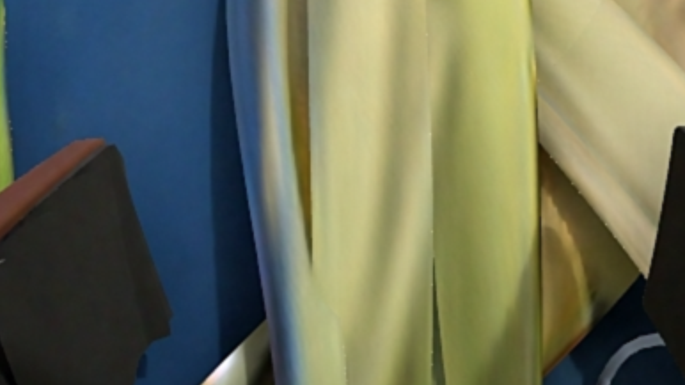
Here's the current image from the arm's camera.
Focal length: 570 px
The point at (629,274) — left of the gripper or not? Answer yes or no.
=> no
In the camera's picture, would you move the gripper up or down to point at the point at (629,274)?
=> Down from the camera's view.
